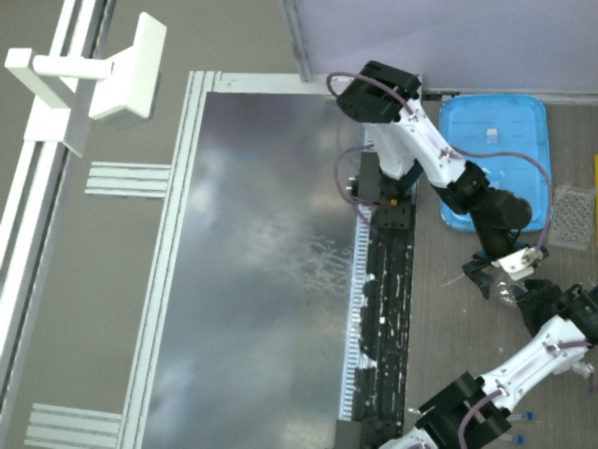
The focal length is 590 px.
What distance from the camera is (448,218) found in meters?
1.346

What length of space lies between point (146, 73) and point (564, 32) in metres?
1.138

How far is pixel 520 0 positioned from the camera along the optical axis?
1.197m

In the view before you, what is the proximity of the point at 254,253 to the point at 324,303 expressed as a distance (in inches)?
8.08

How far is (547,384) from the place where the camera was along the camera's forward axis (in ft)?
3.950

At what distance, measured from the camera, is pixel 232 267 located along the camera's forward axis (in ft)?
4.567

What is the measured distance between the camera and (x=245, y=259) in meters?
1.393

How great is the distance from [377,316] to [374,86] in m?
0.523

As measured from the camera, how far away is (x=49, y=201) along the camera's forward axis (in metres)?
0.450

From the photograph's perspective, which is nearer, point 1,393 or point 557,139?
point 1,393

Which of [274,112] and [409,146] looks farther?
[274,112]

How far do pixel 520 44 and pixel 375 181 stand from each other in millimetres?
443

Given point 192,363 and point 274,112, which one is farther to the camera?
point 274,112

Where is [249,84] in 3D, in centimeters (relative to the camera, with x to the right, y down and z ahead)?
(-12.8, -36.5, 154.8)

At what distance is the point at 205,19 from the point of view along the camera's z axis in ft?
8.520

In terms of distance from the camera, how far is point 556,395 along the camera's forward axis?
1195 mm

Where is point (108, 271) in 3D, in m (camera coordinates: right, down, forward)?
(-0.731, 0.181, 2.279)
